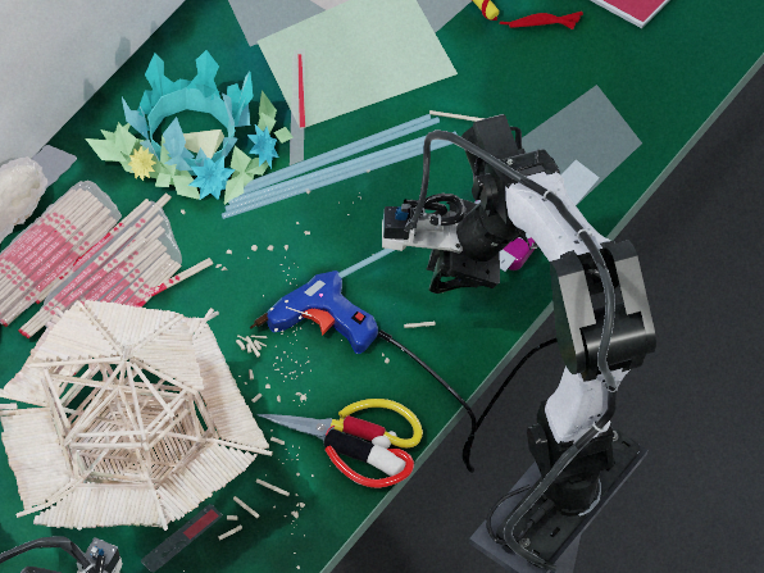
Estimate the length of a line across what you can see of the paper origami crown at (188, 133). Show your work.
Actual size ≈ 14.5 cm
Endpoints: (161, 187), (215, 84)
Size in the image = √((215 − 161)² + (187 − 84)²) = 116 px
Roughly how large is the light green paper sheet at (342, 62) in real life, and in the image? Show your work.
Actual size ≈ 21.3 cm
Endpoints: (281, 90), (430, 24)
Size in the image = √((430 − 281)² + (90 − 24)²) = 163 px
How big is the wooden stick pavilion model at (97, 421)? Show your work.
Actual size ≈ 27.3 cm
Endpoints: (3, 444), (237, 388)
Size in the image = √((237 − 3)² + (444 − 388)²) = 241 px
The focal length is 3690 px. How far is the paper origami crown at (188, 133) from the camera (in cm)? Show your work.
Depth = focal length × actual size ÷ size in the image = 3690 × 14.5 ÷ 116 = 461.2 cm
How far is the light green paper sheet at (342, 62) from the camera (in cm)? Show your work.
Depth = focal length × actual size ÷ size in the image = 3690 × 21.3 ÷ 163 = 482.2 cm
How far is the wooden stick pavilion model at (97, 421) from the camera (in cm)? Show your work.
Depth = focal length × actual size ÷ size in the image = 3690 × 27.3 ÷ 241 = 418.0 cm
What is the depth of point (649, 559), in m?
5.04
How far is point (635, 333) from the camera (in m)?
3.91
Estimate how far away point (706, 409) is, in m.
5.17
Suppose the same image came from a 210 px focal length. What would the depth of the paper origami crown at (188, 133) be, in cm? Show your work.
Depth = focal length × actual size ÷ size in the image = 210 × 14.5 ÷ 116 = 26.2 cm
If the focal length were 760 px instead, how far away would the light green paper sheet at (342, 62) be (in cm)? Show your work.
Depth = focal length × actual size ÷ size in the image = 760 × 21.3 ÷ 163 = 99.3 cm
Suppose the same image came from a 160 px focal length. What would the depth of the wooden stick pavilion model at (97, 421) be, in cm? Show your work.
Depth = focal length × actual size ÷ size in the image = 160 × 27.3 ÷ 241 = 18.1 cm
